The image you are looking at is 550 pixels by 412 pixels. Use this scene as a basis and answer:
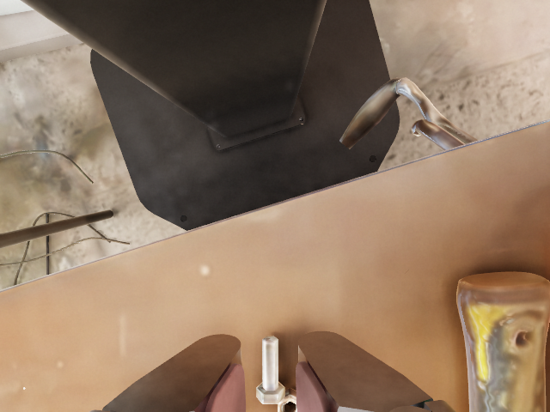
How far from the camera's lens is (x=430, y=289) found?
0.170 meters

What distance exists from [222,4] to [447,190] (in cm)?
14.4

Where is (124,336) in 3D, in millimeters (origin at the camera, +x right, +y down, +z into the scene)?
(-80, 69, 172)

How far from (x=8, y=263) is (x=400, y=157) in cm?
112.0

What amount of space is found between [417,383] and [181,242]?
146mm

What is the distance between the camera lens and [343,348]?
0.129 m

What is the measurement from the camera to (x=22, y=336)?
0.565 feet

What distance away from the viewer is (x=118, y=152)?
0.874 meters

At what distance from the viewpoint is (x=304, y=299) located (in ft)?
0.559

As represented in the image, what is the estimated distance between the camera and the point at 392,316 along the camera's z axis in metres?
0.171

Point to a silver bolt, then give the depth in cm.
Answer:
(277, 393), 16.2 cm

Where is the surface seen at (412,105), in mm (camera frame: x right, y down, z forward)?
(361, -264, 855)

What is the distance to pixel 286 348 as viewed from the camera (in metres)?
0.173

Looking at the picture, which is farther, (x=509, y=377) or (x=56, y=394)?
(x=56, y=394)

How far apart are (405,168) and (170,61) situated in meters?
0.153

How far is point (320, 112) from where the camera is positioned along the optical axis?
609 mm

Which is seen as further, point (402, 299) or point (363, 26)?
point (363, 26)

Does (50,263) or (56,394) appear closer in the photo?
(56,394)
